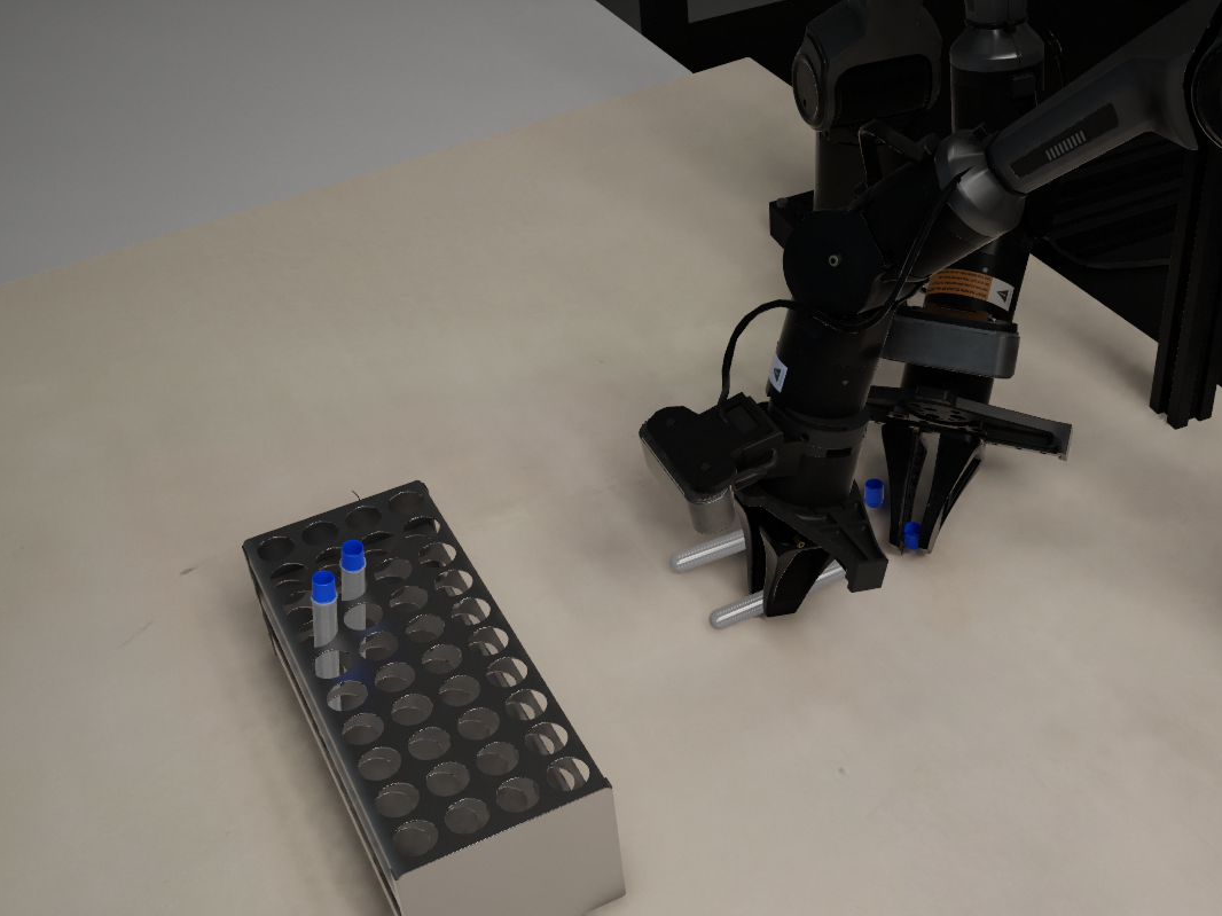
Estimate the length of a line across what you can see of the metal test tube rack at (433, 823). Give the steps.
Actual span ≈ 12.3 cm
Edges: (328, 766), (537, 670)
Apparent span = sqrt((537 - 328)^2 + (766 - 670)^2) = 230 px
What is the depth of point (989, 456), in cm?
112.3
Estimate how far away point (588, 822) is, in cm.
81.6
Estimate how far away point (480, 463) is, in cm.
114.7
